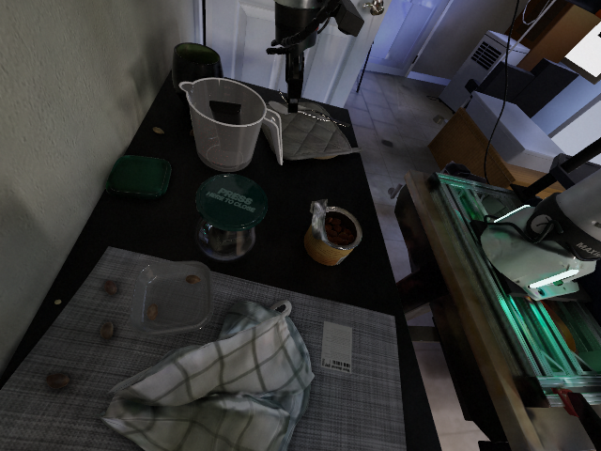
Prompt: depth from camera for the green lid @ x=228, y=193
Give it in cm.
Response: 31.0

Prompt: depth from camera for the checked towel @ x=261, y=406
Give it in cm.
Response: 25.3

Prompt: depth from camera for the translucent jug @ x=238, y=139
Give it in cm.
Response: 40.7

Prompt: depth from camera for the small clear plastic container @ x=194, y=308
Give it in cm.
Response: 32.7

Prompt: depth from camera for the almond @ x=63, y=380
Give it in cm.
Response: 25.0

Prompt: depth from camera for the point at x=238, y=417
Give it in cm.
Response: 23.8

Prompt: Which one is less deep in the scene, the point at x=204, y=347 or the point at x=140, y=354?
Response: point at x=204, y=347

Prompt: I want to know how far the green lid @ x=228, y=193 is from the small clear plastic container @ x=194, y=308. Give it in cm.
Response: 16.0

